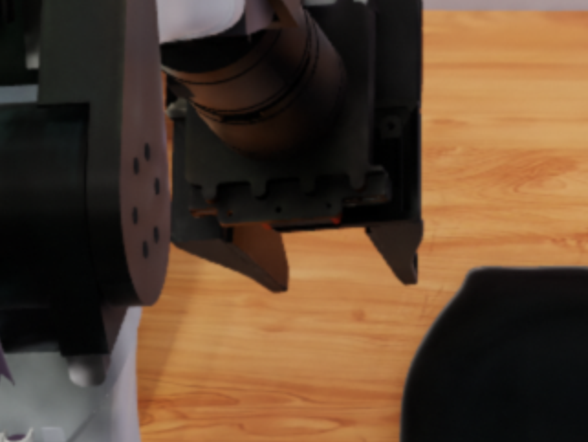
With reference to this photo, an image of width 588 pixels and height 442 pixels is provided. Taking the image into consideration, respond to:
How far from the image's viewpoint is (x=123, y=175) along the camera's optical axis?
1.209m

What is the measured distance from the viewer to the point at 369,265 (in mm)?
1900

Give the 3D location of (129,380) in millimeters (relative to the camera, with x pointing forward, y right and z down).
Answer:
(1275, -51, 49)

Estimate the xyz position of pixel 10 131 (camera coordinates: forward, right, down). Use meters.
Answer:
(1.221, -0.084, -0.026)

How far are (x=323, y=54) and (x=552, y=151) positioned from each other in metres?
0.398

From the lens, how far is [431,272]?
1888mm

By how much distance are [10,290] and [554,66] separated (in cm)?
82.7

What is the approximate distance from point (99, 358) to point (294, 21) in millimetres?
289

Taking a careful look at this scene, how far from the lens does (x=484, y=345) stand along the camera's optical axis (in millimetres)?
1821

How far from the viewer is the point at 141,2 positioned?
124.0cm

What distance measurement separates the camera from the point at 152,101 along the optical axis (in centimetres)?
124.8

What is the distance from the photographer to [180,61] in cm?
151.8

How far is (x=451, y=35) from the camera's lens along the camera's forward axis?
6.748 ft

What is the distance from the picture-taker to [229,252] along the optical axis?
64.94 inches

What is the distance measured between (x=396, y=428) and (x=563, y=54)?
30.3 centimetres

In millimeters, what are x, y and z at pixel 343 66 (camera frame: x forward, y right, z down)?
(1612, 19, -60)
